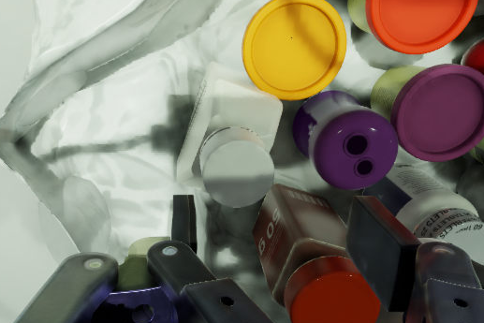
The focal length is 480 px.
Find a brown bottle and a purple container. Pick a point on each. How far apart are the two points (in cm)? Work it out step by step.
Brown bottle: at (315, 230), depth ~ 25.6 cm
Purple container: at (343, 162), depth ~ 24.8 cm
Offset across the image ~ 3.8 cm
Depth offset = 25.6 - 24.8 = 0.8 cm
Distance = sqrt(offset across the image**2 + depth offset**2) = sqrt(3.8**2 + 0.8**2) = 3.9 cm
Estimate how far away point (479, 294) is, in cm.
9.6
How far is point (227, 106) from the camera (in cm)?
21.5
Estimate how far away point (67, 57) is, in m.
0.19
